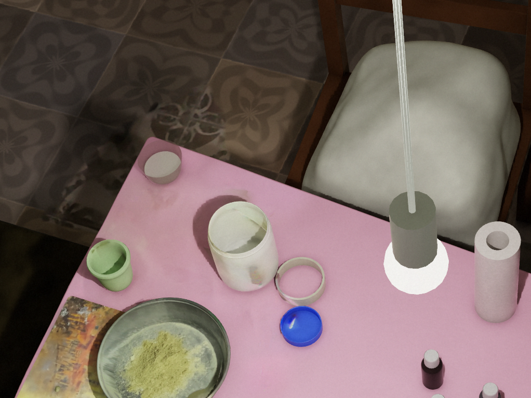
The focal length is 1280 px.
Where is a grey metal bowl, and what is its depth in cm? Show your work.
Location: (164, 382)
Endpoints: (97, 359), (230, 359)
Apparent span = 230 − 97 = 133 px
Physical span ≈ 22.3 cm
Distance from the camera = focal length × physical span / apparent span = 1280 × 22.3 / 133 = 214.6 cm
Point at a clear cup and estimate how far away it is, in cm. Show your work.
Location: (157, 153)
Endpoints: (160, 139), (160, 184)
Apparent span = 184 − 139 = 45 px
Physical span ≈ 8.5 cm
Distance from the camera = focal length × physical span / apparent span = 1280 × 8.5 / 45 = 241.8 cm
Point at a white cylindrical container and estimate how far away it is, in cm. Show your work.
Location: (246, 239)
Endpoints: (231, 202), (253, 290)
Apparent span = √((253 − 231)² + (290 − 202)²) = 91 px
Physical span ≈ 15.8 cm
Distance from the camera = focal length × physical span / apparent span = 1280 × 15.8 / 91 = 222.2 cm
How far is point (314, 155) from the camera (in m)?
2.501
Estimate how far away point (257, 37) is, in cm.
339.7
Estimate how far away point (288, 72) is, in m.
3.321
